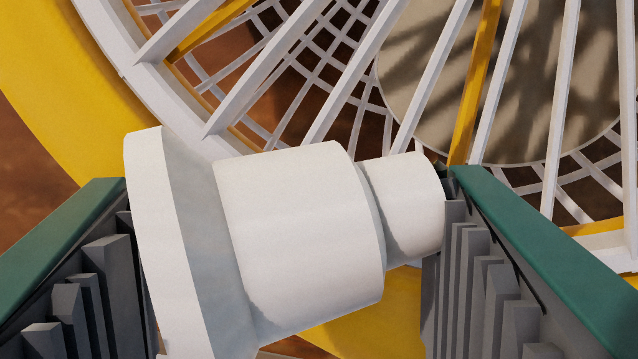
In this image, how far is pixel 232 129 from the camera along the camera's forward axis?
4.89 inches

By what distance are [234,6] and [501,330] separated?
0.291ft

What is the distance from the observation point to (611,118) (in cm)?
14.5

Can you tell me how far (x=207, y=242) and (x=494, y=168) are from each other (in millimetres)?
159

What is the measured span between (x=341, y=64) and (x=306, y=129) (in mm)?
29

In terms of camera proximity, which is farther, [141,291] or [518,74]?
[518,74]

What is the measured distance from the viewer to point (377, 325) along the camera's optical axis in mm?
120

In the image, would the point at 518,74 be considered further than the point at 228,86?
No

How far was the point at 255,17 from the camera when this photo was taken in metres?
0.210

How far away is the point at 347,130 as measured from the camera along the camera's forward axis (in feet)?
0.759

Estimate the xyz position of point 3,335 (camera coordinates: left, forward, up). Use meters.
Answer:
(0.022, 0.042, -0.011)

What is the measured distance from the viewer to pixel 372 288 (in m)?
0.063

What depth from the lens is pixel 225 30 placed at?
200 millimetres

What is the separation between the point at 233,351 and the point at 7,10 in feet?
0.268

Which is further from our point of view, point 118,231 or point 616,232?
point 616,232

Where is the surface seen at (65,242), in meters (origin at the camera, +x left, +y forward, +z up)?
(0.023, 0.056, -0.006)

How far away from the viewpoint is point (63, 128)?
0.369 feet
